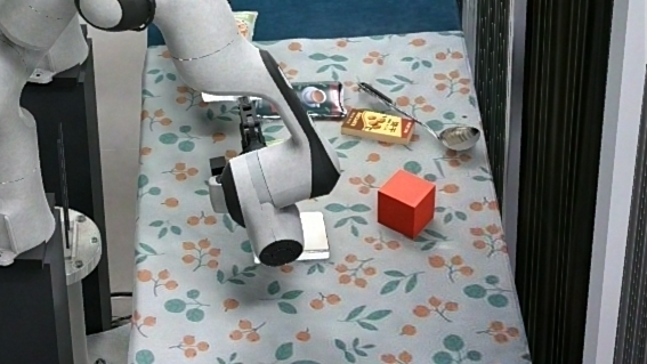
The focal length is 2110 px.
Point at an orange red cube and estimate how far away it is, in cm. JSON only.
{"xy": [403, 216], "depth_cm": 346.9}
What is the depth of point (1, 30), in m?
3.220
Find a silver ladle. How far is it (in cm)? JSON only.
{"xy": [455, 138], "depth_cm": 362.5}
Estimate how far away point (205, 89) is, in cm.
312.2
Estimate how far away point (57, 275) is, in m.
3.557
